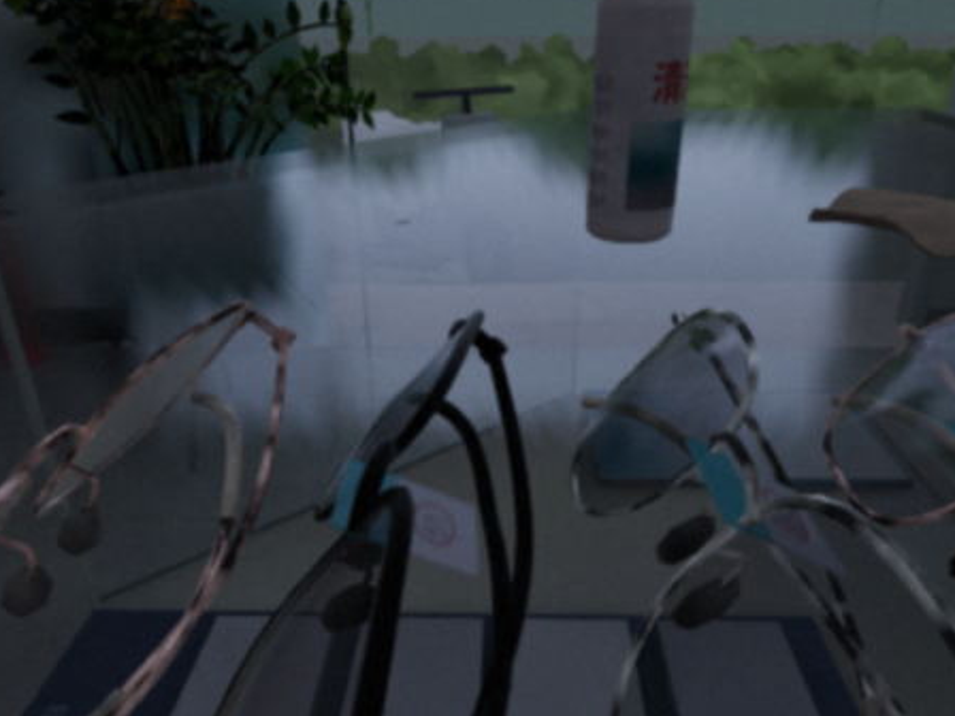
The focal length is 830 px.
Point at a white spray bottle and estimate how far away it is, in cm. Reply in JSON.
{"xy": [644, 111], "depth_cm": 25.8}
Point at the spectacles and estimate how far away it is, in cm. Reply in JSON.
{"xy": [787, 697], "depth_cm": 7.4}
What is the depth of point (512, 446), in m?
0.14
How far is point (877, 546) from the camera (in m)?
0.08
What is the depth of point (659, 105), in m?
0.26
